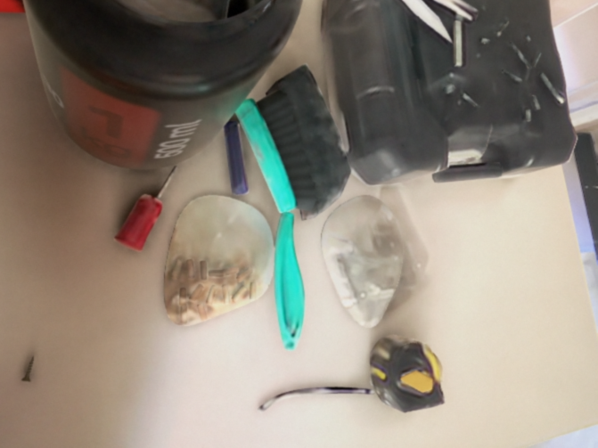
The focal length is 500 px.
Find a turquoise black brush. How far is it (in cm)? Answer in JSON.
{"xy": [301, 162], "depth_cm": 42.3}
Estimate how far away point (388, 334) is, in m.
0.465
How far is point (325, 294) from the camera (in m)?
0.453
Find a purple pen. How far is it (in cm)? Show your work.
Position in the image: (231, 135)
Endpoints: (230, 121), (240, 194)
Size in the image = √((240 - 230)² + (194 - 121)²) = 74 px
Real size ≈ 6.6 cm
Depth = focal length × real size / size in the image = 500 × 6.6 / 74 = 44.6 cm
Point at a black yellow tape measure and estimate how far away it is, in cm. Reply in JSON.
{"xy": [413, 364], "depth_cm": 42.6}
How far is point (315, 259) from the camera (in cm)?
45.6
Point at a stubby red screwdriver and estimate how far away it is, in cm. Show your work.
Position in the image: (146, 215)
Endpoints: (126, 246), (176, 166)
Size in the image = √((176 - 126)² + (246 - 166)²) = 94 px
Real size ≈ 8.0 cm
Depth = focal length × real size / size in the image = 500 × 8.0 / 94 = 42.6 cm
